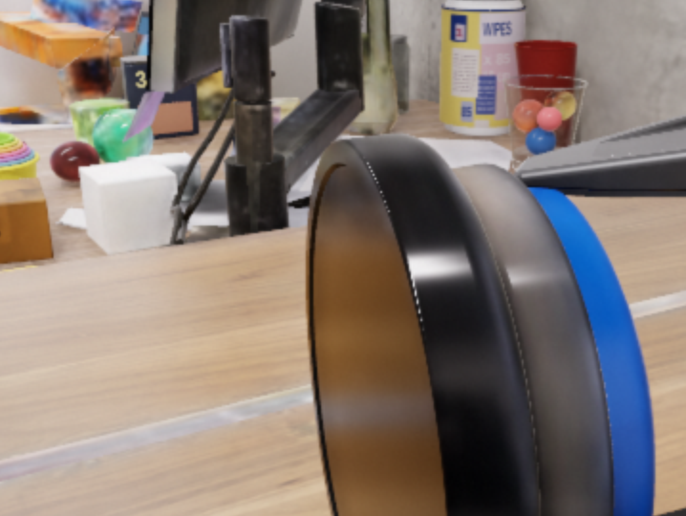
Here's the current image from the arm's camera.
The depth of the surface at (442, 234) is 0.12 m.
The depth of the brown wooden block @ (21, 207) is 0.84 m.
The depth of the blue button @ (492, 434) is 0.11 m.
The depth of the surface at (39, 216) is 0.84 m.
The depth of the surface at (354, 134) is 1.34 m.
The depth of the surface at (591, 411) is 0.12 m.
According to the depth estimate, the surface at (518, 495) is 0.11 m from the camera.
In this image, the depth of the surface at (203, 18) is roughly 1.00 m.
